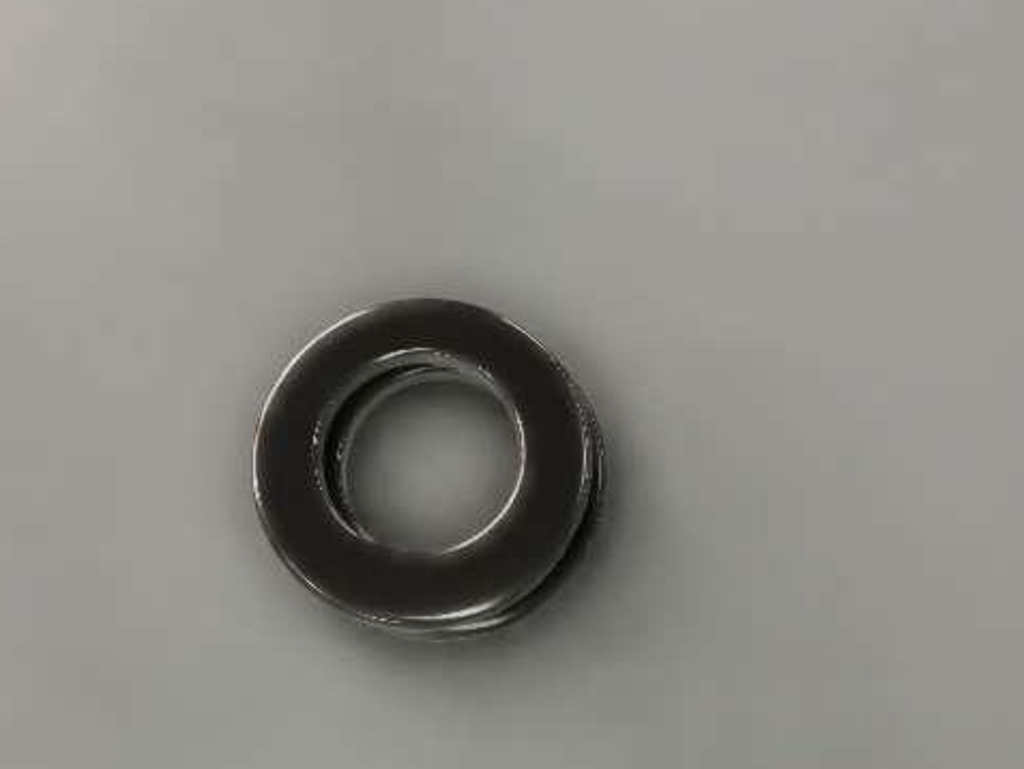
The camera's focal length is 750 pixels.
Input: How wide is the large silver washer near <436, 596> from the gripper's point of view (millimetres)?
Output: 35
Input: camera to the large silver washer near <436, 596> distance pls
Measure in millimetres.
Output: 71
